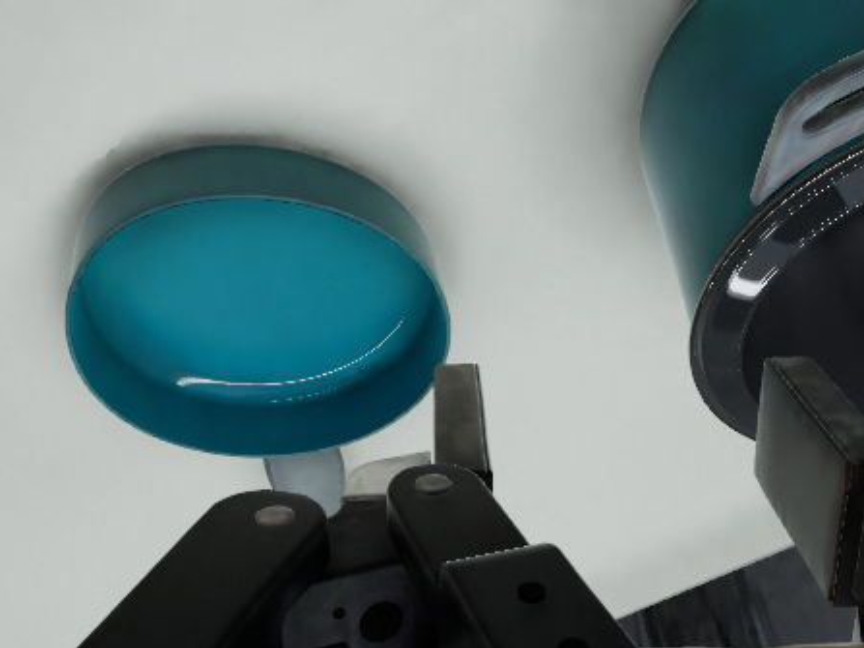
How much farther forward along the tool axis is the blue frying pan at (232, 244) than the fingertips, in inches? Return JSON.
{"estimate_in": 6.3}
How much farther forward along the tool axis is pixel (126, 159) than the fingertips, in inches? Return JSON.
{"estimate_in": 5.8}
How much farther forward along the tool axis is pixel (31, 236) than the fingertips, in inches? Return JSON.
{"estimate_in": 6.1}
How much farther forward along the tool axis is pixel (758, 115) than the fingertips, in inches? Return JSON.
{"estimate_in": 3.5}
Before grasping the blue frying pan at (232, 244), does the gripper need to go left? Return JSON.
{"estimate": true}
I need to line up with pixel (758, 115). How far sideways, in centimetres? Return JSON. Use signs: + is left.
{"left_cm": -4.6}
